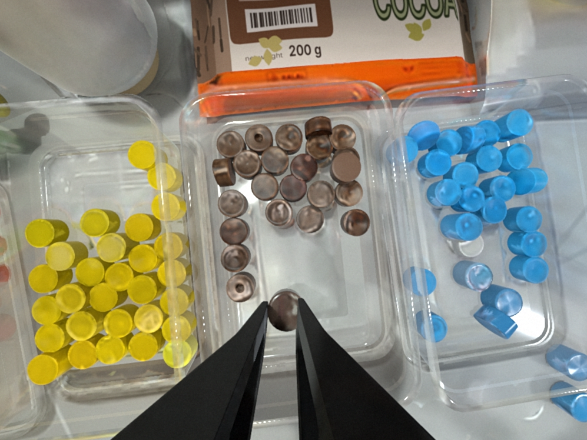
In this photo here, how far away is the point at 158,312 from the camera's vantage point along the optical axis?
13.0 cm

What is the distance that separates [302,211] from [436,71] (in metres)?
0.133

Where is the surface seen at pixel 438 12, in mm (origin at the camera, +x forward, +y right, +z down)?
(134, 100, -142)

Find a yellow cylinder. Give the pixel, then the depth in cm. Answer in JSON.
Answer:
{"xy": [45, 232], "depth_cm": 12.9}

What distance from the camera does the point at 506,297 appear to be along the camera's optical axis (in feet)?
0.432

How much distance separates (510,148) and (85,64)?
26.6 centimetres

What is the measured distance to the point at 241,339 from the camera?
0.220 ft

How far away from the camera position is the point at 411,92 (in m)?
0.137

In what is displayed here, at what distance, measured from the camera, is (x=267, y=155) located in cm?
13.2

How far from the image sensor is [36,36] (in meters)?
0.089

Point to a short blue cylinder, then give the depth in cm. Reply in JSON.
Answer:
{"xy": [422, 137], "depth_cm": 13.2}

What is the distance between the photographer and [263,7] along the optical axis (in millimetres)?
132

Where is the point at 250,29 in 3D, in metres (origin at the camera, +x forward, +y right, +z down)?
(0.132, -0.029, -0.128)

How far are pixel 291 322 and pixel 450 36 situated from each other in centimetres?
21.0

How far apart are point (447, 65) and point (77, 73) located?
0.745 ft

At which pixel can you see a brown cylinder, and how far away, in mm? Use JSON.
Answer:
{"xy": [281, 311], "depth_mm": 100}

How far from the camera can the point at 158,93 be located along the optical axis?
14.5cm
